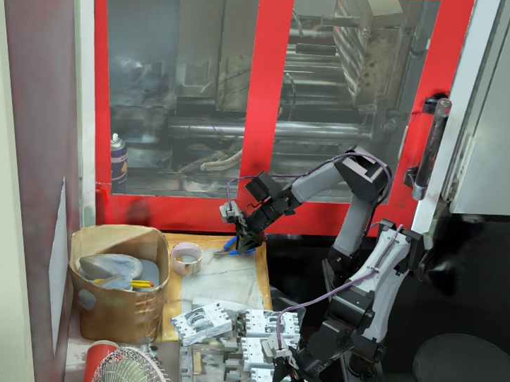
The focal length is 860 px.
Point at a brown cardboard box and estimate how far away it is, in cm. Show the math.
Position in the image: (141, 311)
Opposite edges: (119, 224), (119, 342)
Size in pixels = 342 − 224 = 118 px
Actual size ≈ 29.9 cm
Distance = focal length × actual size ÷ size in pixels = 860 × 29.9 ÷ 118 = 217.9 cm
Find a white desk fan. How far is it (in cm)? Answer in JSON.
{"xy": [119, 368], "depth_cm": 176.0}
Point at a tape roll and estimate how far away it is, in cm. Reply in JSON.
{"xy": [191, 269], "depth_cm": 234.3}
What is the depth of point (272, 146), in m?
2.339
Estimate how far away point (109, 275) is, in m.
2.159
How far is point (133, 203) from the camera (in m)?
2.461
